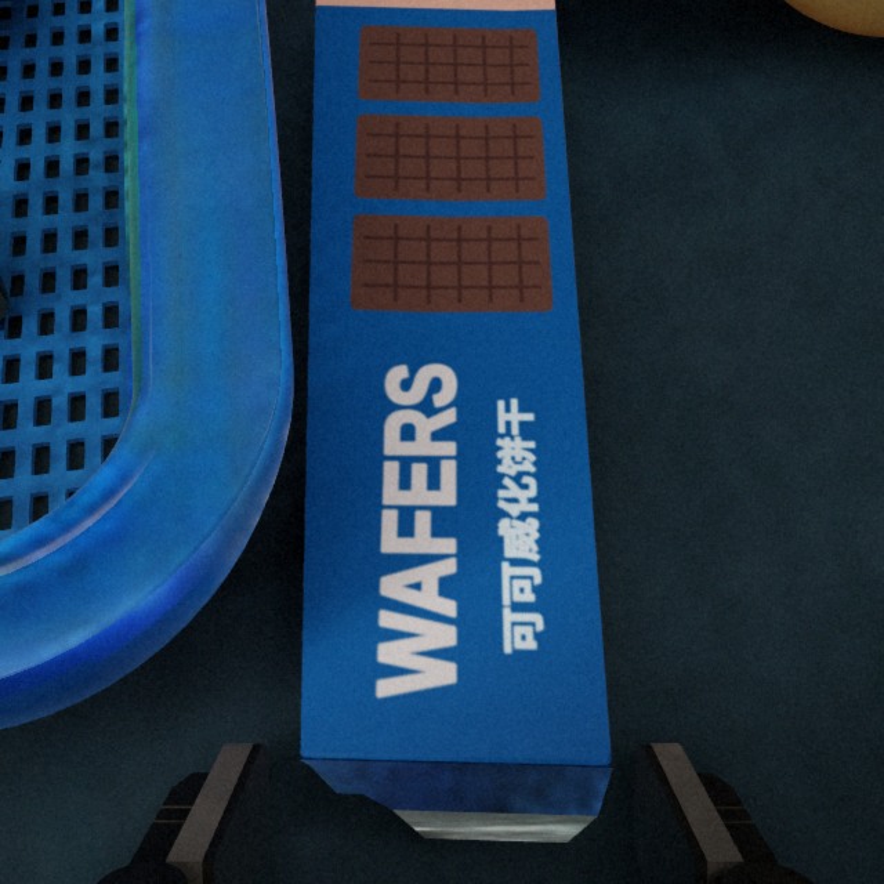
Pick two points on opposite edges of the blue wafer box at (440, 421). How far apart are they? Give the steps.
True size ≈ 4.7 cm
Edge pixels: (306, 421), (587, 421)
Size in the image = 587 - 306 = 281 px
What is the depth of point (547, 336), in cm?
16.2
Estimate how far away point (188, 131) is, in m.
0.115
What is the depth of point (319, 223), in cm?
17.5
